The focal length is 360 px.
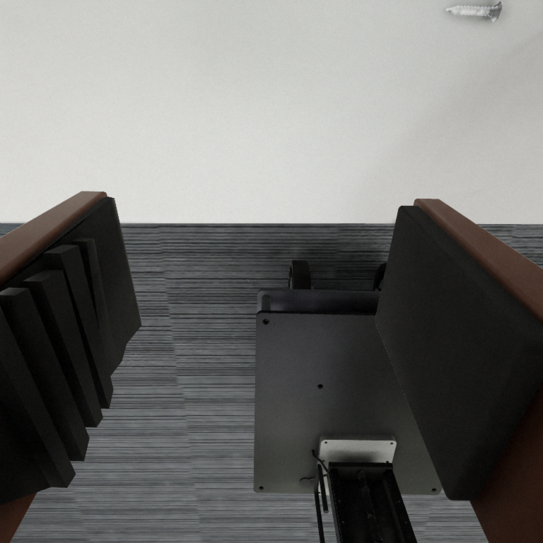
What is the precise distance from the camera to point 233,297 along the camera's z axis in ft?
3.637

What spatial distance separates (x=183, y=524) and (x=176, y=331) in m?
1.014

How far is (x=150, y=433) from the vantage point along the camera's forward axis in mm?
1348

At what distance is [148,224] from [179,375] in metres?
0.535

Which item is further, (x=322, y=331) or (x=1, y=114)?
(x=322, y=331)

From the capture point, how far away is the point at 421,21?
18.3cm

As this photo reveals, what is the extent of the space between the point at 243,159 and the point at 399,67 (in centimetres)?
9.6

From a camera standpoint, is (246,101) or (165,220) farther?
(165,220)

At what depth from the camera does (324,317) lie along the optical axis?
2.252 feet

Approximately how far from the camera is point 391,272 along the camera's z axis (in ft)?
0.212

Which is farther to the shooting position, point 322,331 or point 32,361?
point 322,331

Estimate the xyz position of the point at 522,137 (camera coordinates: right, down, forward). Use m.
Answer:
(0.143, -0.077, 0.207)

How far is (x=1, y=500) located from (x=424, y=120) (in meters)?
0.228

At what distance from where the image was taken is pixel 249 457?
4.617 ft

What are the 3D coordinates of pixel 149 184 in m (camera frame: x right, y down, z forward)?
(-0.073, -0.052, 0.216)

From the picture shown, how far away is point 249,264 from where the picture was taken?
1.063 m

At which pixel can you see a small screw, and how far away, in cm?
(488, 11), 17.7 cm

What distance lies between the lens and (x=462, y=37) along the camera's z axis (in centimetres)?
18.6
